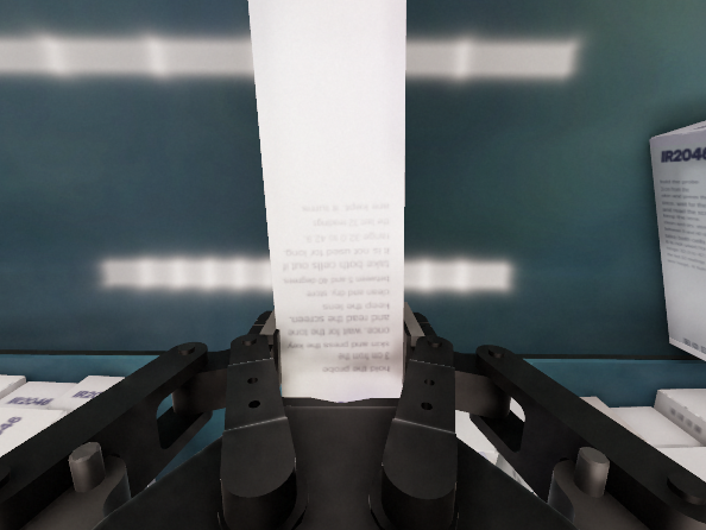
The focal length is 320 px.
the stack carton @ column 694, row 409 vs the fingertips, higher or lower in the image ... lower
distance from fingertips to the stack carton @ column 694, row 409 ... 29.4 centimetres
